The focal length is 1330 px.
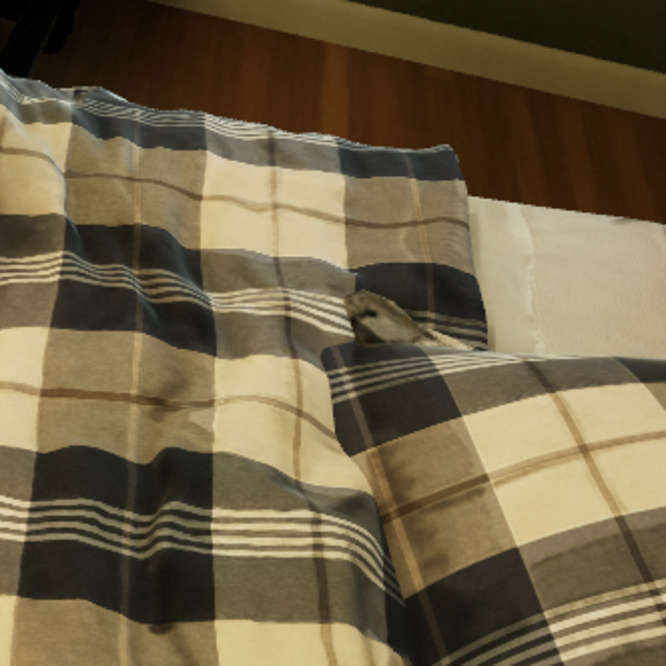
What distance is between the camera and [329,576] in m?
0.949

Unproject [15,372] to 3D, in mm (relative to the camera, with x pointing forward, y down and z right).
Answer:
(1067, 32, -260)

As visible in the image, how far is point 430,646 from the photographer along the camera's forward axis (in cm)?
97.2

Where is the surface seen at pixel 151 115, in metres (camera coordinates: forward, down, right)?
(1.437, -0.238, -0.198)

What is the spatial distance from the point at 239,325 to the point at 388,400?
14.9 cm

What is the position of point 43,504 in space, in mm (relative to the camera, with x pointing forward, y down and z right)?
(958, 126, -212)

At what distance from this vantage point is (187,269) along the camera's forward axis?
4.054 ft

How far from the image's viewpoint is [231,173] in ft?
4.438

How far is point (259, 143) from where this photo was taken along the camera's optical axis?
1.426 meters

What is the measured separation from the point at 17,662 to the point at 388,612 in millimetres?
276

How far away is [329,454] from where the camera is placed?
1095 mm

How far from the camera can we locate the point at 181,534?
95.9 cm

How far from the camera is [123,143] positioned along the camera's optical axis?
133.7cm

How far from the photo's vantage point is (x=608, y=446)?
3.430 ft
